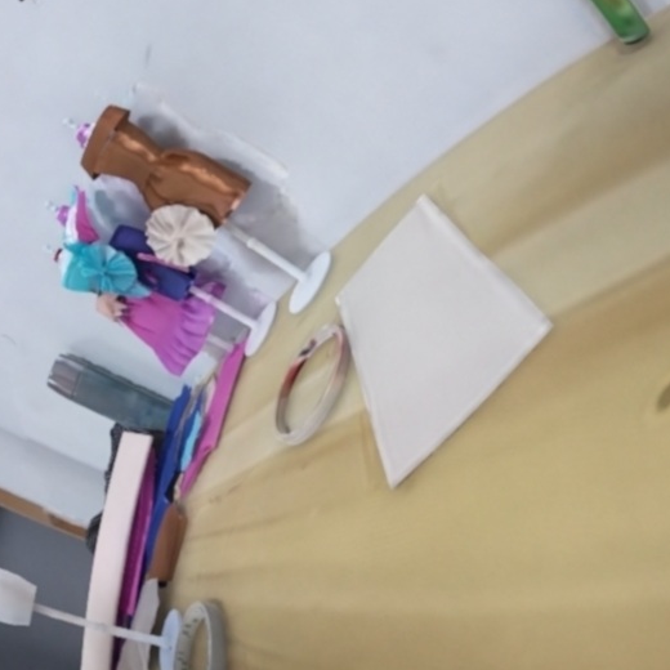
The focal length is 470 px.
Comparing the white paper sheet at [419, 347] and the point at [481, 120], the more distant object is the point at [481, 120].
Comparing the grey flask at [146, 414] and the point at [507, 403], the more distant object is the grey flask at [146, 414].
Comparing the point at [269, 621] and the point at [275, 196], the more distant object is the point at [275, 196].
Comparing the point at [430, 652] and the point at [62, 468], the more distant object is the point at [62, 468].
The point at [519, 289] is at a depth of 173 millimeters.
The grey flask at [146, 414] and the white paper sheet at [419, 347] sit about 626 millimeters from each other.
